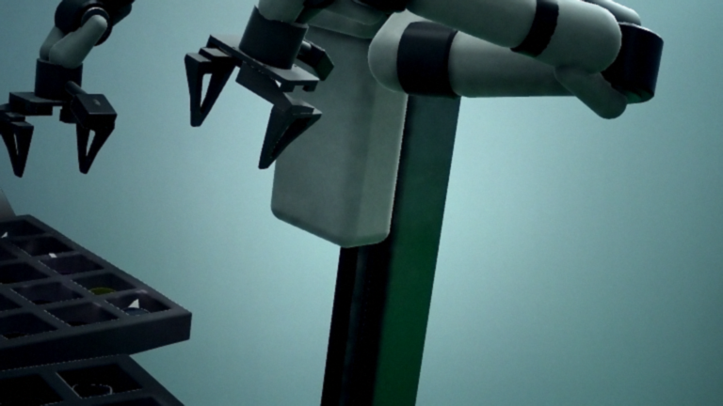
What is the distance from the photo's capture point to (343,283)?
1.682 metres

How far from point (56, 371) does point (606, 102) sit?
0.596 m

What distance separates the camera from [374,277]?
1.632m

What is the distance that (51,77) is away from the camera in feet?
4.666

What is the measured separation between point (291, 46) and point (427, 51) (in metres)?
0.220

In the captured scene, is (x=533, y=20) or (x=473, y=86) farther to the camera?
(x=473, y=86)

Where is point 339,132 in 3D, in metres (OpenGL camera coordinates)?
(-0.029, 0.090, -1.489)

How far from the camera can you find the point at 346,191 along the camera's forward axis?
1.492 meters

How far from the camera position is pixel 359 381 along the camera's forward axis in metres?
1.674

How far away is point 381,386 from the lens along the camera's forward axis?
168.4 cm

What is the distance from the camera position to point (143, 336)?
129.9 centimetres

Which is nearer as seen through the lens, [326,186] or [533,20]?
[533,20]

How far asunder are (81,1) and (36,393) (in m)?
0.576

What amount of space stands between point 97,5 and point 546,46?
60.7 cm

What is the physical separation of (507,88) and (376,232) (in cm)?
34.8

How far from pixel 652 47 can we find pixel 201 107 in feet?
1.524

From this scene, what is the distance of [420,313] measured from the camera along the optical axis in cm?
169.9

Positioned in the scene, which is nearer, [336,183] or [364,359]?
[336,183]

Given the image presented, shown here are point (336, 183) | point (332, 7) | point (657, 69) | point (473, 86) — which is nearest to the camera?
point (332, 7)

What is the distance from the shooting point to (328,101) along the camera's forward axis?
4.919 feet

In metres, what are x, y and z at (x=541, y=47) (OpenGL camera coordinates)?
(0.174, 0.150, -1.111)

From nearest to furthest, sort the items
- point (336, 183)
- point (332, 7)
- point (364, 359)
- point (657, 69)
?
point (332, 7) → point (657, 69) → point (336, 183) → point (364, 359)

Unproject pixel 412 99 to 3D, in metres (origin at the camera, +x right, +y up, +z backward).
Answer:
(0.070, 0.141, -1.569)
